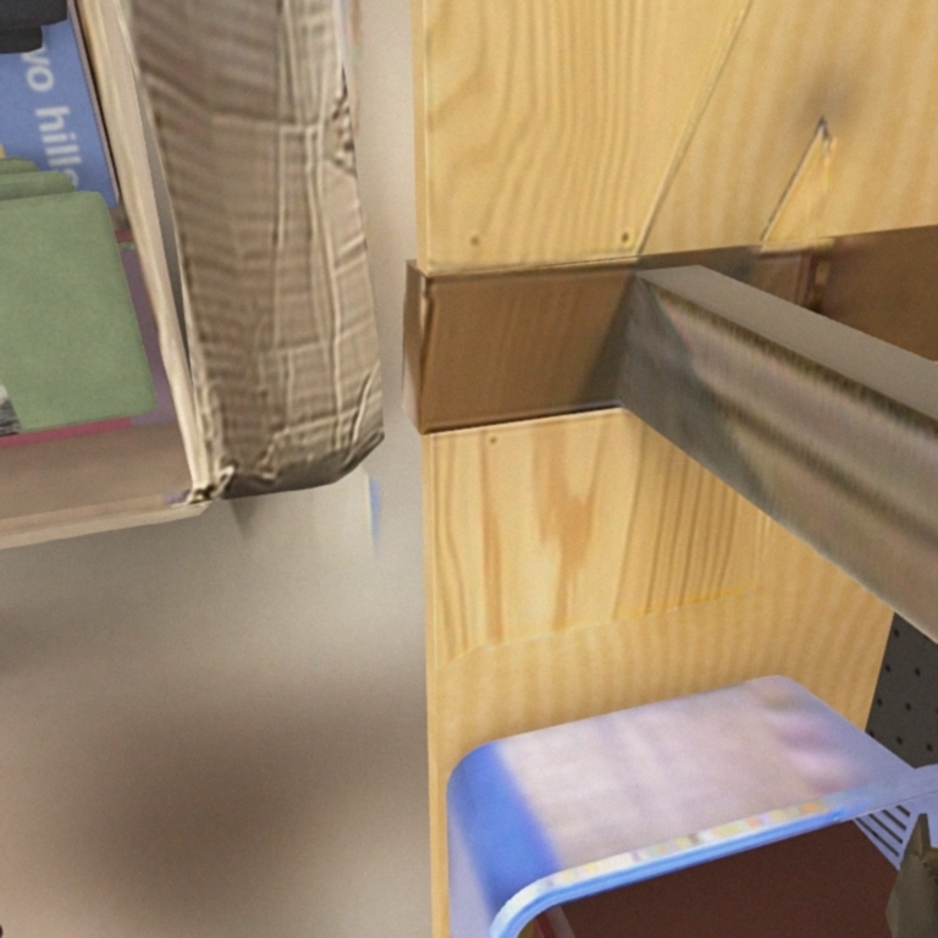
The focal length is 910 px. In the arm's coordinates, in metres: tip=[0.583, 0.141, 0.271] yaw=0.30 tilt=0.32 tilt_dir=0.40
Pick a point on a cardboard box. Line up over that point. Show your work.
Cardboard box: pixel (249, 308)
Spot straight below the gripper: (216, 246)
Gap right in the picture: about 0.012 m
Gap up in the picture: about -0.029 m
Picture right, in the arm's axes = (cos(yaw), sin(yaw)) = (cos(0.30), sin(0.30)) = (0.955, 0.296)
Picture up, in the arm's axes = (-sin(yaw), cos(yaw)) = (-0.296, 0.955)
Move = gap right * picture right + gap up * picture up = 0.012 * (0.955, 0.296) + (-0.029) * (-0.296, 0.955) = (0.020, -0.024) m
Target = tip + move = (0.583, 0.141) + (0.020, -0.024) = (0.603, 0.117) m
Length of the move = sqrt(0.020^2 + (-0.024)^2) = 0.031 m
Already lined up (within 0.02 m)? 0.031 >= 0.02, so no
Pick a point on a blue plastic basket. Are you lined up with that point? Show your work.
Blue plastic basket: pixel (820, 770)
Spot straight below the gripper: (216, 246)
Gap right in the picture: about 0.239 m
Gap up in the picture: about -0.229 m
Picture right, in the arm's axes = (cos(yaw), sin(yaw)) = (cos(0.30), sin(0.30)) = (0.955, 0.296)
Picture up, in the arm's axes = (-sin(yaw), cos(yaw)) = (-0.296, 0.955)
Move = gap right * picture right + gap up * picture up = 0.239 * (0.955, 0.296) + (-0.229) * (-0.296, 0.955) = (0.296, -0.148) m
Target = tip + move = (0.583, 0.141) + (0.296, -0.148) = (0.879, -0.007) m
Length of the move = sqrt(0.296^2 + (-0.148)^2) = 0.331 m
Lined up (within 0.02 m)? 0.331 >= 0.02, so no
